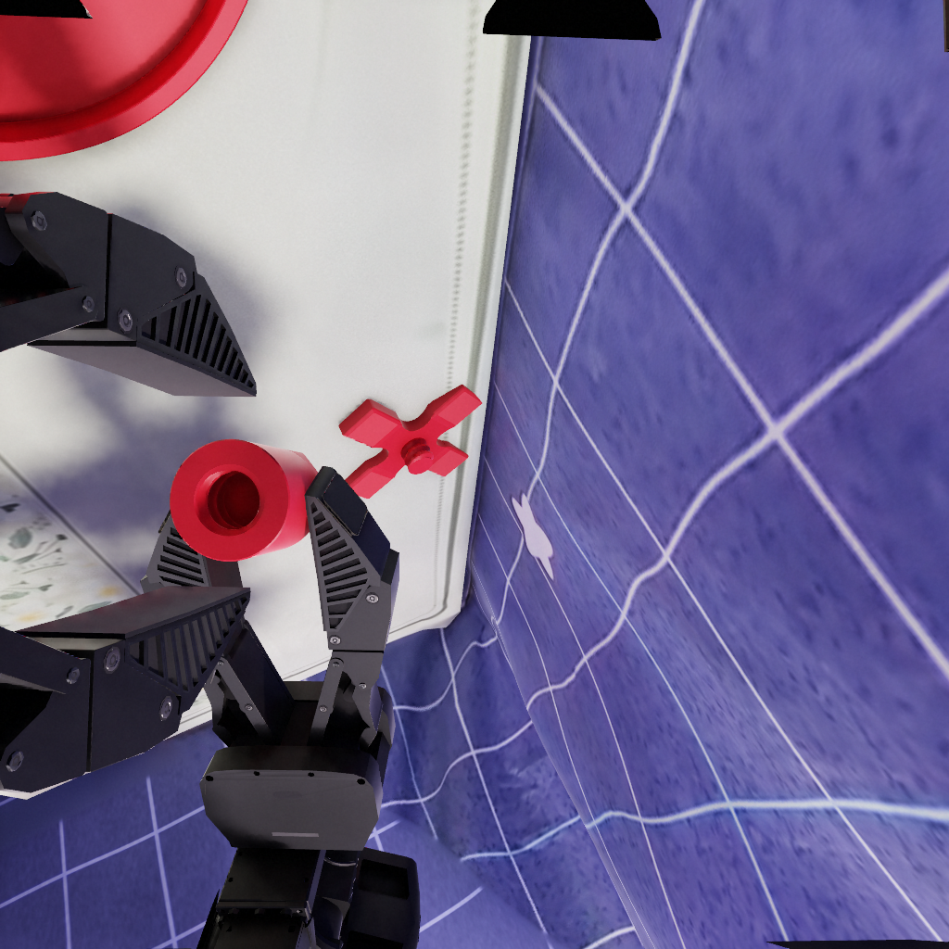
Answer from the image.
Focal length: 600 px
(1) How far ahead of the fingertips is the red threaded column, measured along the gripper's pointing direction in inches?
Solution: 0.7 inches.
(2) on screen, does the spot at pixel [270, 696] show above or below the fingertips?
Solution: Below.
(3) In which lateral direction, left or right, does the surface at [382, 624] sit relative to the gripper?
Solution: Right.
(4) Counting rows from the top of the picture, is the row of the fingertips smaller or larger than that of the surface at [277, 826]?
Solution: Smaller.
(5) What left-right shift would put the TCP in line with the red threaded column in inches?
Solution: Left by 0.4 inches.
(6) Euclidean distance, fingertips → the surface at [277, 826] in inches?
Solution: 7.0 inches.
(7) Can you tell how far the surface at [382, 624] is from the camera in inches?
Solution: 9.8 inches.
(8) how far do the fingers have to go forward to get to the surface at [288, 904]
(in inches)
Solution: 3.2 inches.
